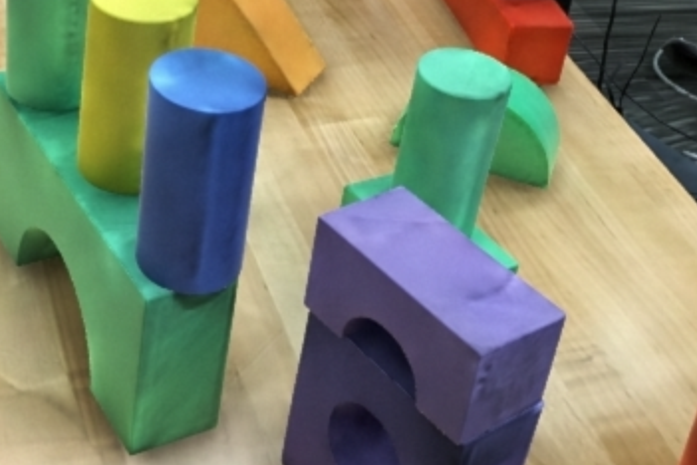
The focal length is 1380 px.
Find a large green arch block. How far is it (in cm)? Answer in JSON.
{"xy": [139, 358], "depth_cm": 47.9}
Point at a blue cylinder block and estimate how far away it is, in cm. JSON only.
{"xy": [219, 110], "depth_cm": 42.9}
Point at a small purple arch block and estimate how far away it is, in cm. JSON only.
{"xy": [485, 316], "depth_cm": 41.5}
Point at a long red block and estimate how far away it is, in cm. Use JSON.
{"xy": [525, 36], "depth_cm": 74.5}
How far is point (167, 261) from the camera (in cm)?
46.2
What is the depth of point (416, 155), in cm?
55.3
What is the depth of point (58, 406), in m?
0.523
